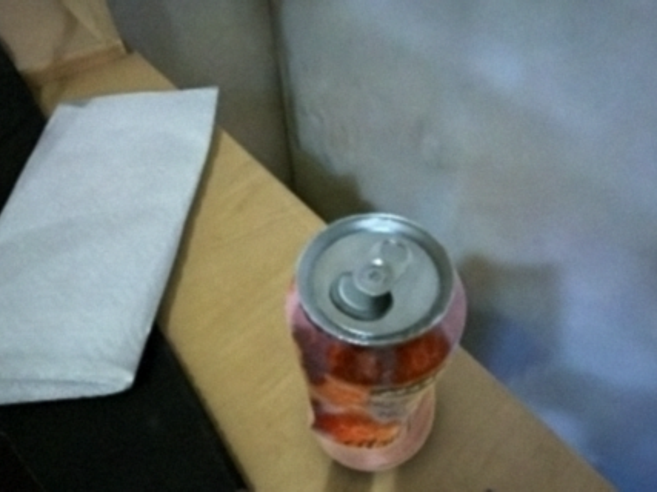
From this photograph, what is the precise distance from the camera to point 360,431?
0.179 metres

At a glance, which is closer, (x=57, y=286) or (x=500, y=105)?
(x=57, y=286)

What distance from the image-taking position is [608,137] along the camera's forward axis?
1.565 ft

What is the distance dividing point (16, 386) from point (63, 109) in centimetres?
27.8

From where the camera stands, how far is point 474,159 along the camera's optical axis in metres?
0.648

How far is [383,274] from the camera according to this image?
0.155 meters

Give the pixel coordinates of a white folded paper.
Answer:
[105, 176]

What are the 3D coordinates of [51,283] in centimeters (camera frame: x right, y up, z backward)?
(-17.4, -2.4, -29.7)

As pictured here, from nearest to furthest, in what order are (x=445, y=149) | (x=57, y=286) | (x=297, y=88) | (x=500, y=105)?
(x=57, y=286) < (x=500, y=105) < (x=445, y=149) < (x=297, y=88)

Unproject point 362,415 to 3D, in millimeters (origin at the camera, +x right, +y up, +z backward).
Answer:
(13, -64, -172)

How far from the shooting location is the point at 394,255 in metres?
0.161

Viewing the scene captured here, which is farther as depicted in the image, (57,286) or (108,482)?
(57,286)

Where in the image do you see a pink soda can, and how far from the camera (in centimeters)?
(360, 362), 14.2 centimeters

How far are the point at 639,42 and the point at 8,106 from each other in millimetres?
589

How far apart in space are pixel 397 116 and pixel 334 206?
376 millimetres

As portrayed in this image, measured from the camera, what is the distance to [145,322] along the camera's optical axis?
0.903 feet

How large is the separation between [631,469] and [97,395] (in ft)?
2.645

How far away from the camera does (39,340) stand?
0.268 meters

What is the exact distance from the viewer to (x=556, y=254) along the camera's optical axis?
0.614 m
